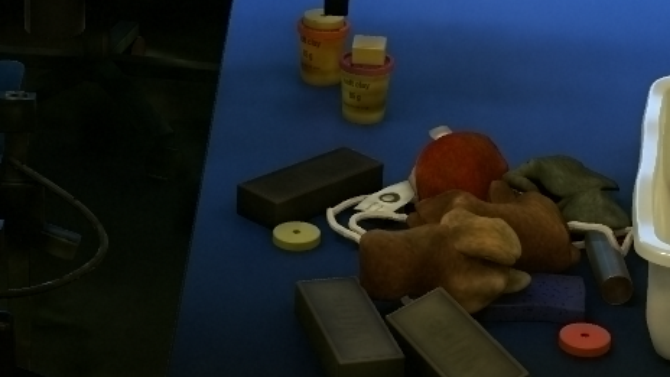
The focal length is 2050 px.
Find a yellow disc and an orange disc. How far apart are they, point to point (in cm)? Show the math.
Yellow disc: pixel (285, 236), depth ≈ 164.4 cm
Orange disc: pixel (576, 340), depth ≈ 151.4 cm
Gap in the image plane ≈ 23.5 cm
Depth gap = 164.4 − 151.4 = 13.0 cm
Total distance = √(gap in the image plane² + depth gap²) = √(23.5² + 13.0²) = 26.9 cm
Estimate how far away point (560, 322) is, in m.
1.554
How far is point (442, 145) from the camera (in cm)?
168.9
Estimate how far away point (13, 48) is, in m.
3.760
